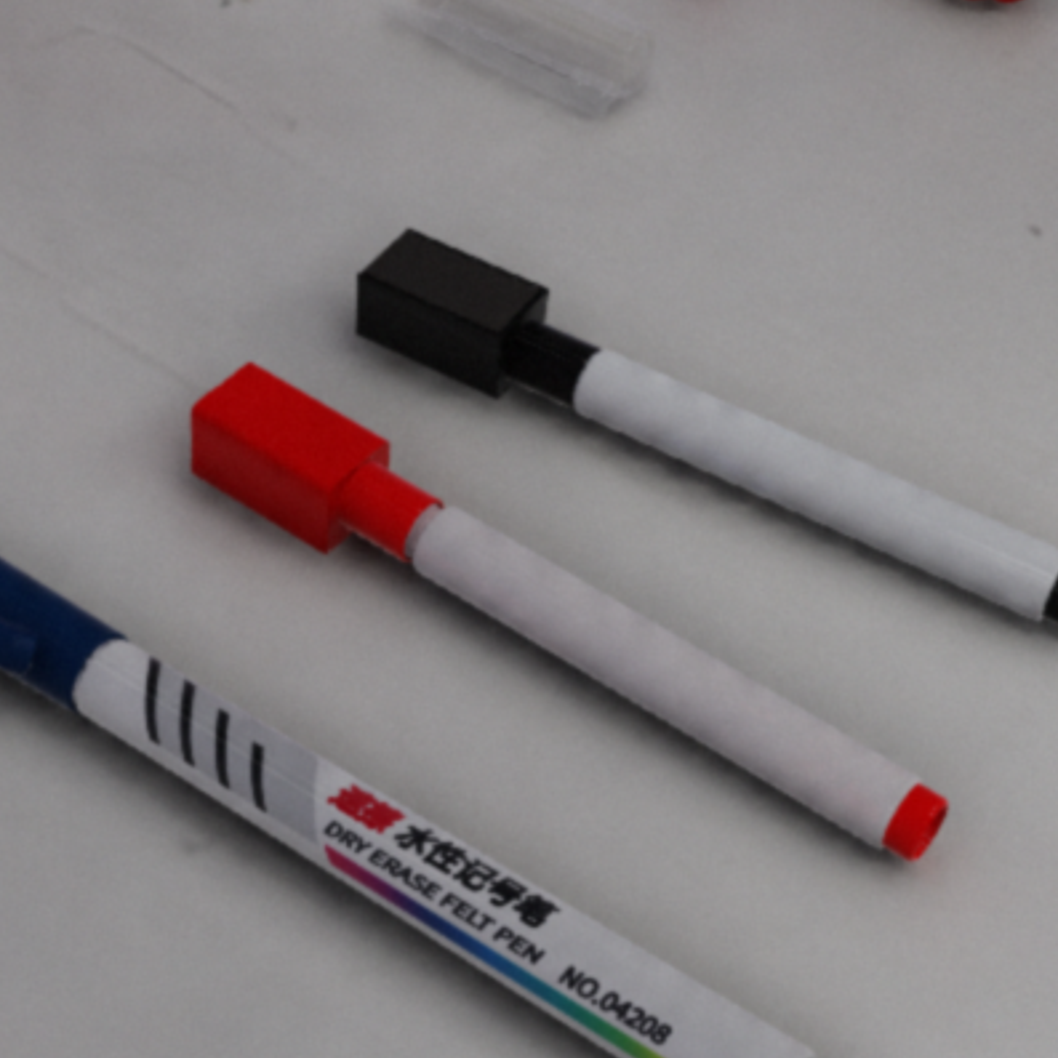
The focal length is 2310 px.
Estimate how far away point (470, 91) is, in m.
0.368
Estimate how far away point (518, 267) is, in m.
0.337
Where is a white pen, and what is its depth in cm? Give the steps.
Pixel: (318, 814)
Opposite edges: (446, 945), (495, 863)
Apparent size = sqrt((495 - 446)^2 + (945 - 863)^2) = 96 px
True size: about 1.0 cm
Distance = focal length * true size / apparent size = 2310 * 1.0 / 96 = 24.1 cm
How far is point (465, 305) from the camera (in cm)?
31.0
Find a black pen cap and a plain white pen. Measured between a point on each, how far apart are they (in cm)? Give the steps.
Black pen cap: at (462, 326), depth: about 30.9 cm
Plain white pen: at (651, 656), depth: about 27.0 cm
Gap across the image: about 4.8 cm
Depth gap = 30.9 - 27.0 = 3.9 cm
Straight-line distance = sqrt(gap across the image^2 + depth gap^2) = sqrt(4.8^2 + 3.9^2) = 6.2 cm
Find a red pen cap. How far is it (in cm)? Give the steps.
Pixel: (262, 419)
Opposite edges: (277, 525), (343, 415)
Apparent size = sqrt((343 - 277)^2 + (525 - 415)^2) = 128 px
True size: about 1.7 cm
Distance = focal length * true size / apparent size = 2310 * 1.7 / 128 = 30.7 cm
